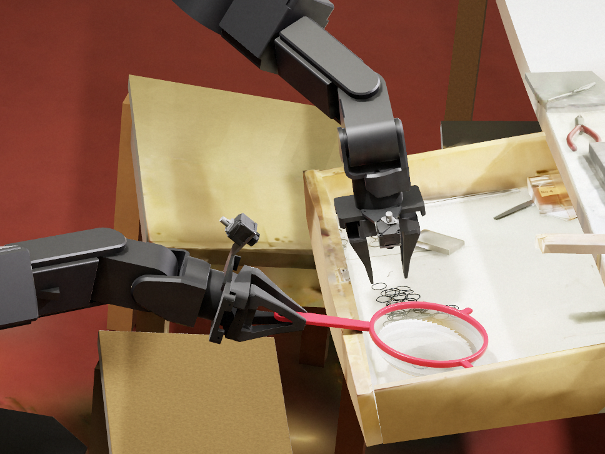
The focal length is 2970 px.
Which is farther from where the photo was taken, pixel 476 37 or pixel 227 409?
pixel 476 37

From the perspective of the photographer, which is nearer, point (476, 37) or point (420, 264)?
point (420, 264)

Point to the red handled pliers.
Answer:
(593, 134)

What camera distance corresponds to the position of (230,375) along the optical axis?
3.743 meters

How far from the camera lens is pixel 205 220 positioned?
162.59 inches

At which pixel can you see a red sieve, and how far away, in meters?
(424,343), 3.416 meters

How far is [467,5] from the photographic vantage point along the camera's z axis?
485.7cm

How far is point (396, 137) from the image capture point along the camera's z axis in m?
3.430

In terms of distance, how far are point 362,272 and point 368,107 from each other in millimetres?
281

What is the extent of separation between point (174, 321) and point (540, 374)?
16.44 inches

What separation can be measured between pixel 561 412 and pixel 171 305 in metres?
0.451

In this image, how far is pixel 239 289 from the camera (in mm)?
3312

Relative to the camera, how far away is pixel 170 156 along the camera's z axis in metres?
4.309

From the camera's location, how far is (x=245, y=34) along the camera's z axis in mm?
3552

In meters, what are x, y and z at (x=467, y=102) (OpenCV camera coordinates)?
(0.274, -0.207, 4.930)

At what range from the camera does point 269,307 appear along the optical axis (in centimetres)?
333.2

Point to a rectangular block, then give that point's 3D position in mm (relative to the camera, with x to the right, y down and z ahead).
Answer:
(436, 244), at (166, 22, 3679)

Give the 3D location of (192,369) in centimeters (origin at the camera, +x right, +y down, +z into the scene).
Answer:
(-13.9, 18.0, 374.7)

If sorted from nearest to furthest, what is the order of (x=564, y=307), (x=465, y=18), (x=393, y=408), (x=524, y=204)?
(x=393, y=408) → (x=564, y=307) → (x=524, y=204) → (x=465, y=18)

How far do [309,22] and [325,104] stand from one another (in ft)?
0.332
